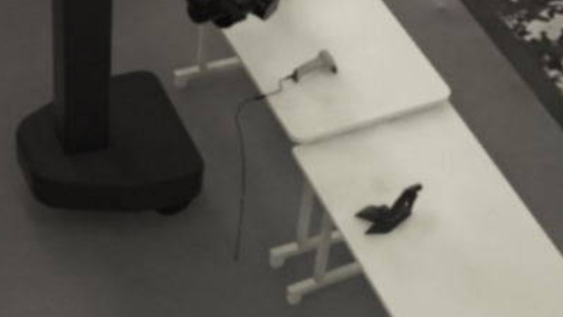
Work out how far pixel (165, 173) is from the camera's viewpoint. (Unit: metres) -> 4.86
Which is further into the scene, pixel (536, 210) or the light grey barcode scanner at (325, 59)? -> pixel (536, 210)
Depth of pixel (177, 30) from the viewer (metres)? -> 5.84
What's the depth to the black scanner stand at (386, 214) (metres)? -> 4.17
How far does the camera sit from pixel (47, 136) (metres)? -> 4.93
